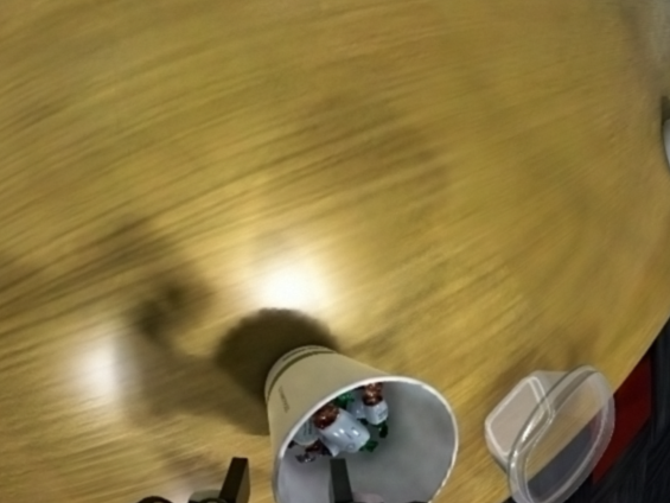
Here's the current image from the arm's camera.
Camera-wise, the wrapped candy seen at (349, 435) or the clear plastic container seen at (540, 447), which is closer?

That's the wrapped candy.

What's the distance between the clear plastic container seen at (540, 447) and the wrapped candy seen at (349, 435)?

About 0.238 metres, straight-line.

Depth estimate for point (161, 113), please.

Maybe 0.220 metres.

Answer this for the image: point (113, 362) closer to the camera than point (333, 341)? Answer yes or no.

Yes

From the camera's viewpoint, is point (607, 167) closer in than point (203, 231)? Answer yes or no.

No

Let me know the depth of point (99, 106).

Depth: 0.205 metres.

distance camera point (261, 122)

0.241 metres.

